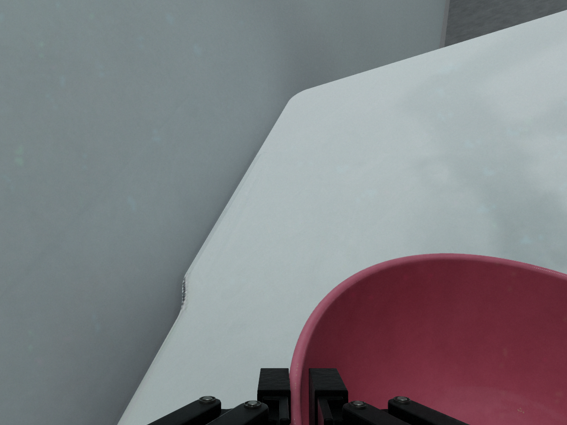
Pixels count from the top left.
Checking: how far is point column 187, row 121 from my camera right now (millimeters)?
I'd estimate 489 millimeters.
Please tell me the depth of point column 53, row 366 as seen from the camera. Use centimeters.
32.6 centimeters.
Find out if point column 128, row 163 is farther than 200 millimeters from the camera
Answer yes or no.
Yes
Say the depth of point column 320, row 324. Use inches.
Depth: 5.3 inches.
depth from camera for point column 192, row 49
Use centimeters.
Point column 192, row 49 sits about 51.3 centimeters away.
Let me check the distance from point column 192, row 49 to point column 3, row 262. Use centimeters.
approx 32.6 centimeters
